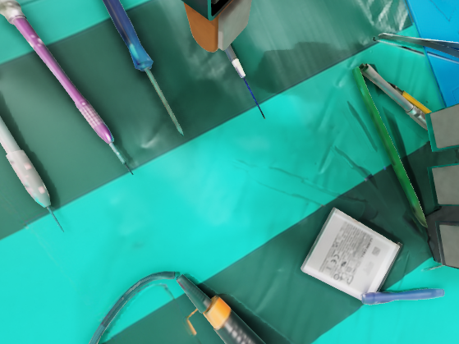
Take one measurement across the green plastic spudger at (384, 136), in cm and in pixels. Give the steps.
True span: about 14.1 cm
Edges: (354, 68), (424, 226)
Span in the image = sqrt((424 - 354)^2 + (226 - 68)^2) = 173 px
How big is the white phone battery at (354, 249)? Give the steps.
True span: about 5.2 cm
Edges: (335, 288), (366, 226)
Span in the image = sqrt((366 - 335)^2 + (288 - 226)^2) = 69 px
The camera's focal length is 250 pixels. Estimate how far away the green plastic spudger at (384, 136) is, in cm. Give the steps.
Depth = focal length * true span / span in the image = 250 * 14.1 / 173 = 20.4 cm
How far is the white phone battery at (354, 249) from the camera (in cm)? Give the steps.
Depth = focal length * true span / span in the image = 250 * 5.2 / 69 = 18.8 cm
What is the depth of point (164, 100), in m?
0.158
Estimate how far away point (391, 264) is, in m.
0.202
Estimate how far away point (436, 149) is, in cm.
18.1
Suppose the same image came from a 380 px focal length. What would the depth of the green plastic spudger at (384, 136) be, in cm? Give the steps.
Depth = focal length * true span / span in the image = 380 * 14.1 / 173 = 31.0 cm
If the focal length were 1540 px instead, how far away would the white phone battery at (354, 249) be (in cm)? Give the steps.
Depth = focal length * true span / span in the image = 1540 * 5.2 / 69 = 116.1 cm
